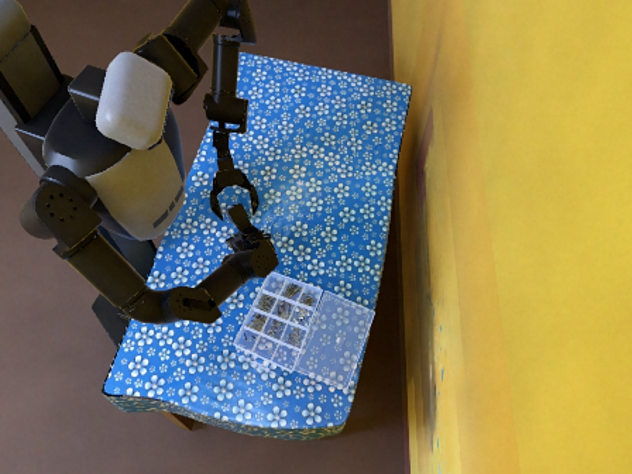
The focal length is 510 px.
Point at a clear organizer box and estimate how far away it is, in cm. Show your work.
Position in the image: (320, 351)
Endpoints: (248, 311), (361, 352)
Apparent span = sqrt((361 - 248)^2 + (352 - 311)^2) = 120 px
Physical span ≈ 36.8 cm
Distance from the camera = focal length * physical span / apparent span = 510 * 36.8 / 120 = 156.4 cm
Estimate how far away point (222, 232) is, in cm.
167.6
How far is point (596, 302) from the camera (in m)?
0.68
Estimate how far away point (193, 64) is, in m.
1.23
